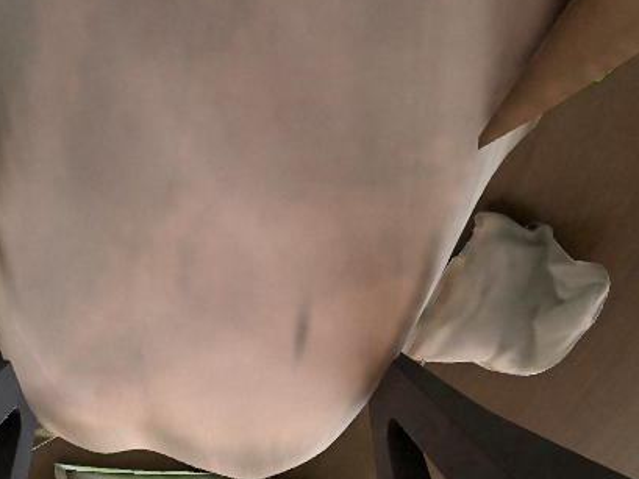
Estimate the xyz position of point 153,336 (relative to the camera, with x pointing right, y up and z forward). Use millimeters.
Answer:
(-25, -15, 89)

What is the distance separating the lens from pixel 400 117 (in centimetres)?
6.7

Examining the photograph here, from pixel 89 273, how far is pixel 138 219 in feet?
0.043

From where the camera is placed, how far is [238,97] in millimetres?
60

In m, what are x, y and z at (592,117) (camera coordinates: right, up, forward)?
(0.105, 0.043, 0.212)

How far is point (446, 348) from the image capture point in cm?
23.1

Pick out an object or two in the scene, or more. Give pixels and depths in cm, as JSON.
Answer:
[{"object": "white cloth", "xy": [513, 284], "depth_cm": 22.5}]

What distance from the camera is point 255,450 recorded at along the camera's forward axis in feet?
0.423

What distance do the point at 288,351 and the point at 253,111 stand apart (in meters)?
0.049

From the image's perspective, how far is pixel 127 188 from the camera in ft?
0.219

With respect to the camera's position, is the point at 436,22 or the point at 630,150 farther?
the point at 630,150

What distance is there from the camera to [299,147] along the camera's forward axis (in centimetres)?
6.7

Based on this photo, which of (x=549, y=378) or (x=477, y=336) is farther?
(x=549, y=378)

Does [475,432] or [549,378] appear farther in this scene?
[549,378]

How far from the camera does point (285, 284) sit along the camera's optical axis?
85 mm

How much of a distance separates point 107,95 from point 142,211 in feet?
0.055

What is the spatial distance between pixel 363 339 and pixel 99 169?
2.09 inches

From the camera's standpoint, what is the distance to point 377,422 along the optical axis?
0.382ft
